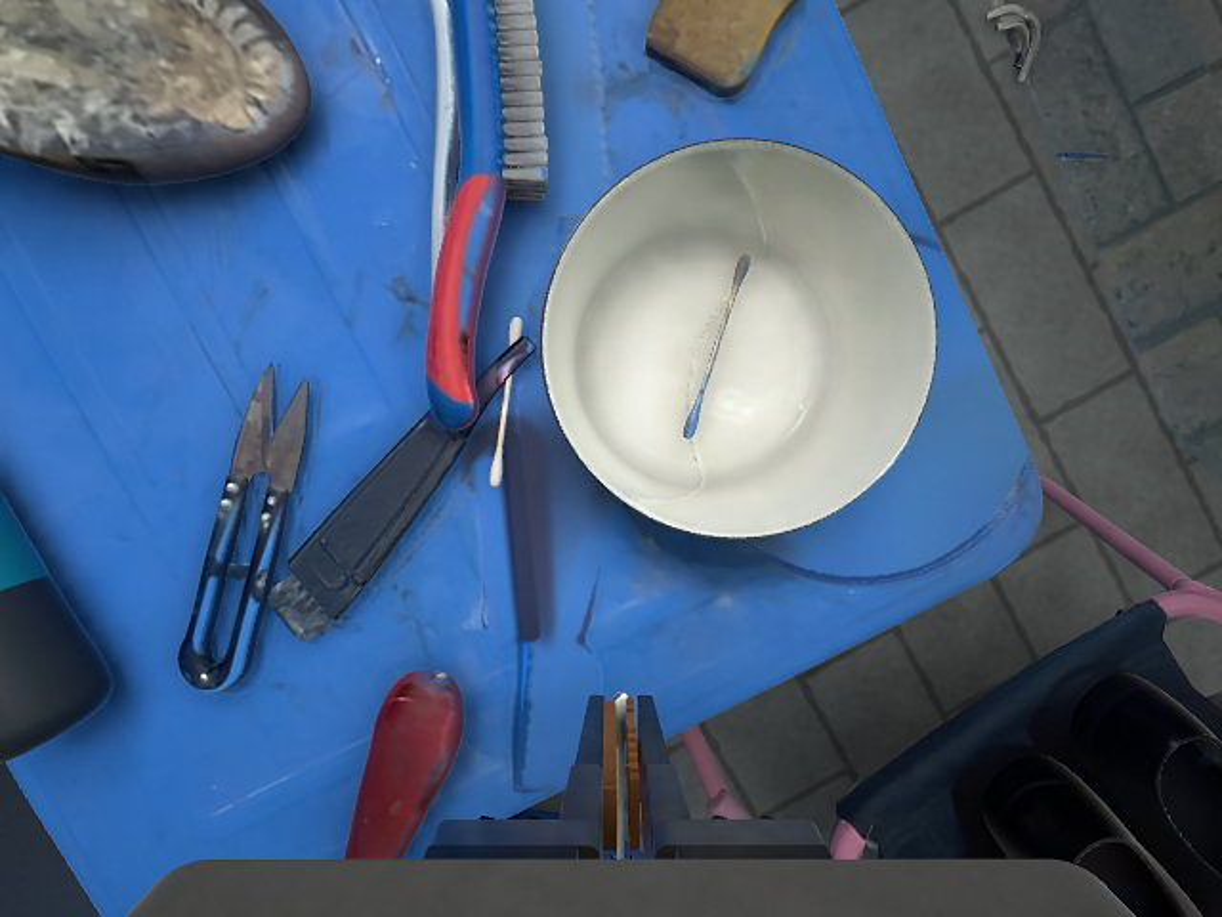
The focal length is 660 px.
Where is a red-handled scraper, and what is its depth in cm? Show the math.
Location: (386, 810)
Opposite edges: (366, 758), (446, 778)
Size in pixels = √((446 - 366)² + (778 - 758)²) = 82 px
True size ≈ 2.9 cm
Distance = focal length · true size / size in pixels = 660 · 2.9 / 82 = 23.3 cm
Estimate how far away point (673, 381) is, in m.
0.243
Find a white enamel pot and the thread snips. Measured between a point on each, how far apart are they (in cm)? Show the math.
White enamel pot: at (625, 402), depth ≈ 24.3 cm
Thread snips: at (193, 665), depth ≈ 24.4 cm
Gap in the image plane ≈ 18.7 cm
Depth gap = 24.4 - 24.3 = 0.1 cm
Distance = √(gap in the image plane² + depth gap²) = √(18.7² + 0.1²) = 18.7 cm
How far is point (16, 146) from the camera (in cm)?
20.3
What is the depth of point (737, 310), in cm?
24.1
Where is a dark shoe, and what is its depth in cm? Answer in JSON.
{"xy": [1035, 791], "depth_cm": 39.8}
